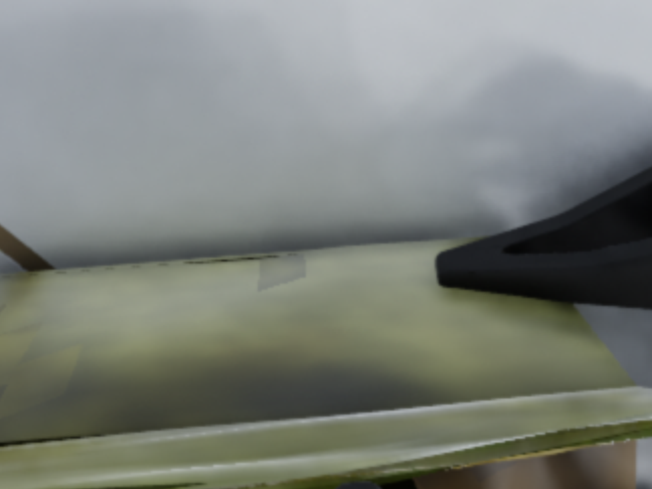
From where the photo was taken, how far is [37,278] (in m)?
0.238

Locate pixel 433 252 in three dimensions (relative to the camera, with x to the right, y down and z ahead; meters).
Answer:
(0.026, 0.002, 0.236)

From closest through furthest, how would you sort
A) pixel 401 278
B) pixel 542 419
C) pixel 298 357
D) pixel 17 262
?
pixel 542 419 → pixel 298 357 → pixel 401 278 → pixel 17 262

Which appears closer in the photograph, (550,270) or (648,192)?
(550,270)

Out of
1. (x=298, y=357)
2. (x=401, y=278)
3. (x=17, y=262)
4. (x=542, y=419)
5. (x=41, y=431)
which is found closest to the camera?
(x=542, y=419)

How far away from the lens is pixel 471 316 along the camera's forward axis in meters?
0.195

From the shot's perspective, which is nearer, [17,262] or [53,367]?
[53,367]

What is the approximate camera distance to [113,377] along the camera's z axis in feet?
0.585

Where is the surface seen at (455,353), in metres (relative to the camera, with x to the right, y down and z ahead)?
(0.024, 0.020, 0.180)

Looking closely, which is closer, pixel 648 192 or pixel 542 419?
pixel 542 419

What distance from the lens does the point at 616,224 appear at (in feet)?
0.740

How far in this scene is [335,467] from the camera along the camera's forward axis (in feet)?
0.418

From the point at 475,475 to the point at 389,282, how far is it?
62 millimetres

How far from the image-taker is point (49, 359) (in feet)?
0.618

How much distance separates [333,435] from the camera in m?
0.144

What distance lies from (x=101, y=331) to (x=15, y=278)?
49 mm

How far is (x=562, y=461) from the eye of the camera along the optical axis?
0.165 metres

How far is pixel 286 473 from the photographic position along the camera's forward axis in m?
0.126

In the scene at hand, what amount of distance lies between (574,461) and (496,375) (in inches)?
0.79

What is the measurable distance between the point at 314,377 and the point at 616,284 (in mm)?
66

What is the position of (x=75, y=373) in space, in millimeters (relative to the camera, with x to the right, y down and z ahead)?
(-45, 23, 181)

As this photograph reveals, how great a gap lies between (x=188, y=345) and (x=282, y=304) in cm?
2.5

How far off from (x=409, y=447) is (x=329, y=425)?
1.5 cm
